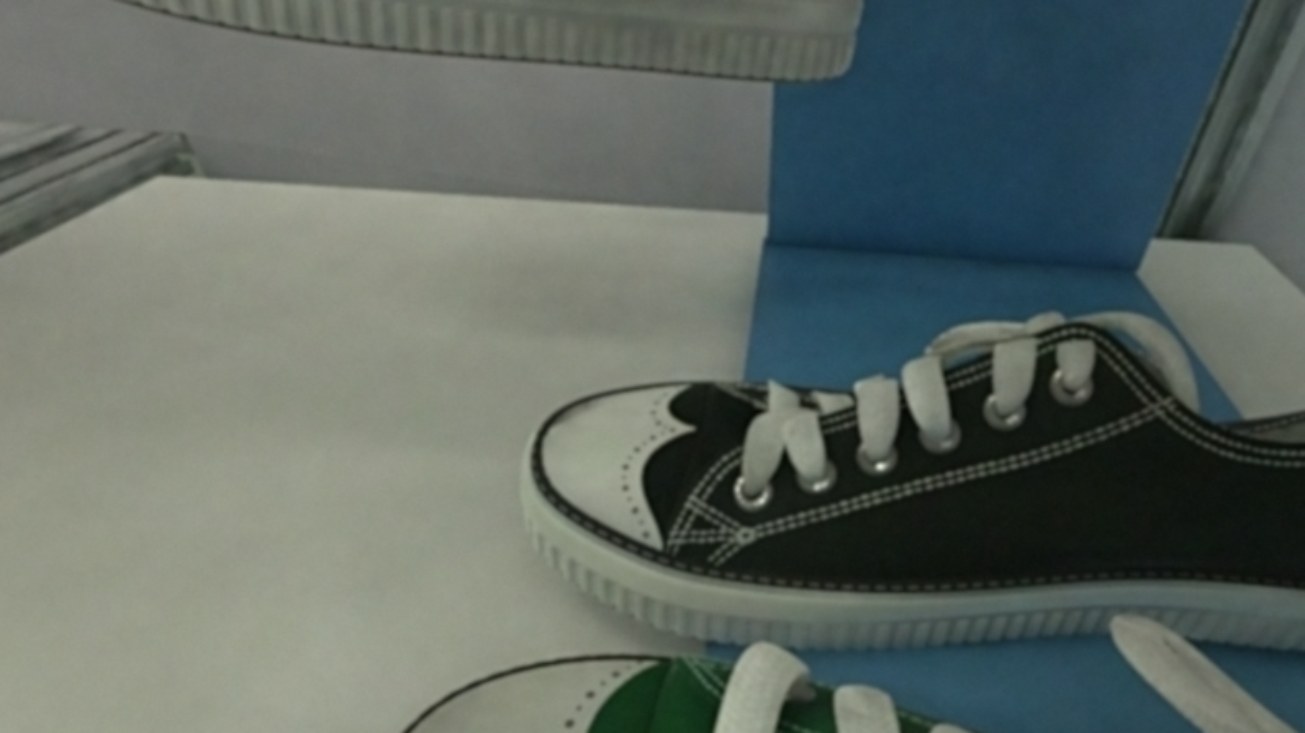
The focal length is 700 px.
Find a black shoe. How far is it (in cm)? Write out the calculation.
Position in the image: (1294, 548)
Edge pixels: (1020, 324), (1020, 636)
Size in pixels = 636 - 324 = 312 px
Real size ~ 8.6 cm
Depth = focal length * real size / size in pixels = 700 * 8.6 / 312 = 19.3 cm
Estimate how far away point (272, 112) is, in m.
0.505
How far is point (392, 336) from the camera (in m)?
0.324
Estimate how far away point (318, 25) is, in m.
0.176
